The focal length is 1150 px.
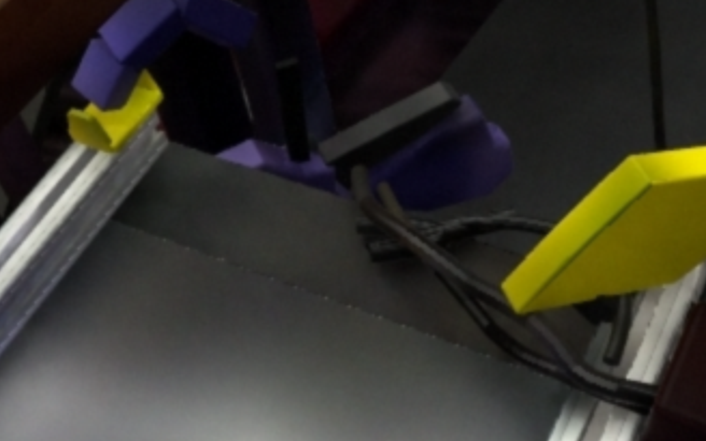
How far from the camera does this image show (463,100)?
630mm

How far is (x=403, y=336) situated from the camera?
460 mm

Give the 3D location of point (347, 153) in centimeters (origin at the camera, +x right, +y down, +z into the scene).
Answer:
(-0.3, -3.5, 60.3)

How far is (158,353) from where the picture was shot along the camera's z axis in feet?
1.546

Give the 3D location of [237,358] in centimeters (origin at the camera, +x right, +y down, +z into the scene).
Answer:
(-4.7, 5.6, 46.4)

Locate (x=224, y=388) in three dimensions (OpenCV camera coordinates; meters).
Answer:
(-0.051, 0.067, 0.456)

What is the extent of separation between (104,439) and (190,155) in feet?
0.527

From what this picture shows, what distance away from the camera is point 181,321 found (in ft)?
1.574

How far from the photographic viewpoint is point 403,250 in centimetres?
48.9

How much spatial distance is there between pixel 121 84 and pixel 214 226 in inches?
3.03

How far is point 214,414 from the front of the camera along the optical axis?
44.9 centimetres

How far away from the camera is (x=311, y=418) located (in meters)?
0.443

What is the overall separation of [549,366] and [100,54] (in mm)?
239

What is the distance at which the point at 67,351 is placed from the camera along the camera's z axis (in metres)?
0.478

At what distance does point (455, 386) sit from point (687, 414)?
9.7 cm

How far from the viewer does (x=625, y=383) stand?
0.383 meters
